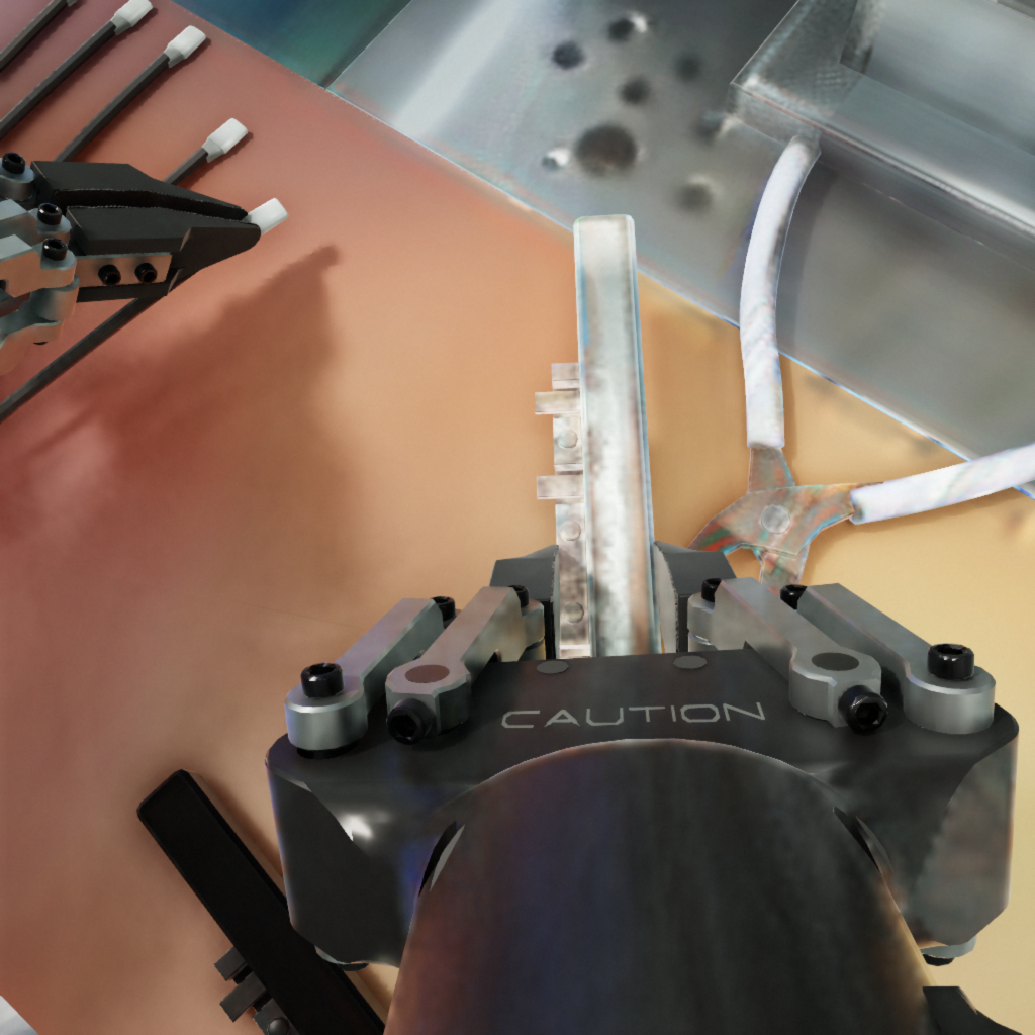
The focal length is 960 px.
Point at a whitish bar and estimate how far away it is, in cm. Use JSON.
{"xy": [596, 598], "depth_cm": 22.1}
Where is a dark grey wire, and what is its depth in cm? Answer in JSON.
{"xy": [44, 14], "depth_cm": 34.7}
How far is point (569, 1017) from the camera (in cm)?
6.0
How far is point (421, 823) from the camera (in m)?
0.105
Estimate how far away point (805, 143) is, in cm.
29.6
